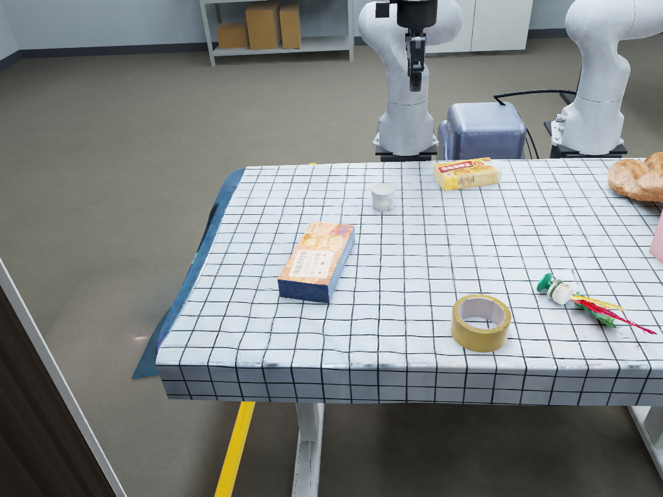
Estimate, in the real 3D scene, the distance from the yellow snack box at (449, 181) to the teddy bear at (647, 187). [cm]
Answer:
Looks like 41.7 cm.
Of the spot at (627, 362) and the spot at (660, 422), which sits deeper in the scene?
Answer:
It's the spot at (660, 422).
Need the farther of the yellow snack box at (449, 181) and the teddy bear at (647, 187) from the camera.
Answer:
The more distant is the yellow snack box.
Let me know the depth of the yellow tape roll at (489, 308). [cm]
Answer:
Close to 92.5 cm.
